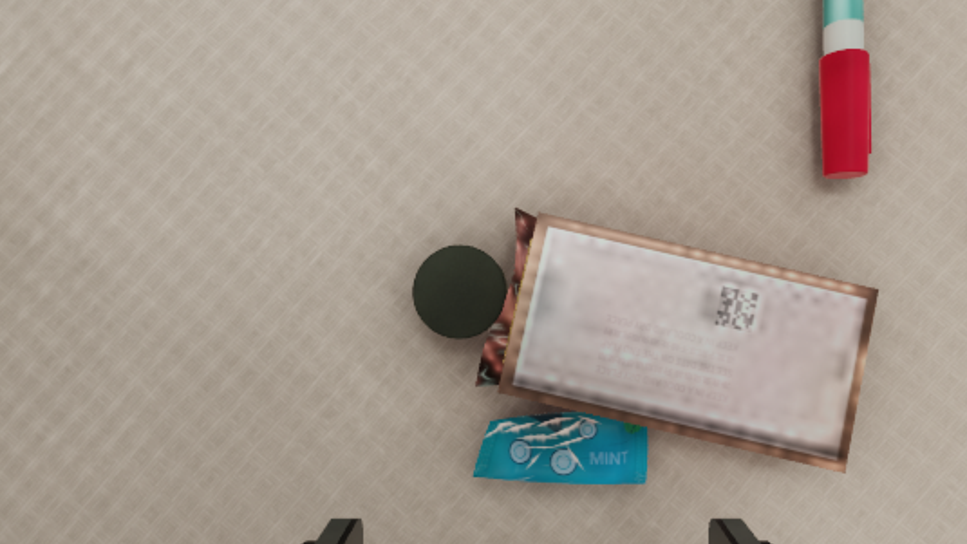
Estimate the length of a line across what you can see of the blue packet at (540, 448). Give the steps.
Real size ~ 5.9 cm
Edges: (480, 448), (648, 448)
Apparent size = 648 - 480 = 168 px
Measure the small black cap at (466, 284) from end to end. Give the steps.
Real size ~ 3.1 cm
Edges: (426, 325), (493, 258)
Apparent size = sqrt((493 - 426)**2 + (325 - 258)**2) = 95 px
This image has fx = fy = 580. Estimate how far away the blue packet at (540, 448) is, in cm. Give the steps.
Depth = focal length * real size / apparent size = 580 * 5.9 / 168 = 20.4 cm
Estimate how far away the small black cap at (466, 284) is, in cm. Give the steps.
Depth = focal length * real size / apparent size = 580 * 3.1 / 95 = 18.9 cm
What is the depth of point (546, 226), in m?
0.181
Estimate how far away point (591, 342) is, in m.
0.179
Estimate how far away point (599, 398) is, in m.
0.178
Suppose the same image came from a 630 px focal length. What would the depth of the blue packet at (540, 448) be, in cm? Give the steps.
Depth = focal length * real size / apparent size = 630 * 5.9 / 168 = 22.1 cm
